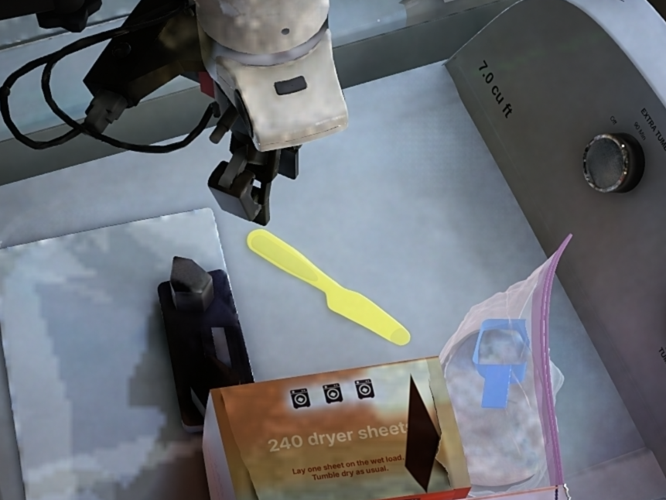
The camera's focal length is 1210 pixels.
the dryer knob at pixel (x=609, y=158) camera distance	98.6 centimetres.
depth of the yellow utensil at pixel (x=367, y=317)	104.0 centimetres.
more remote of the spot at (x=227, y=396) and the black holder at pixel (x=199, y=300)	The black holder at pixel (x=199, y=300).
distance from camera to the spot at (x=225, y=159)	111.4 centimetres.
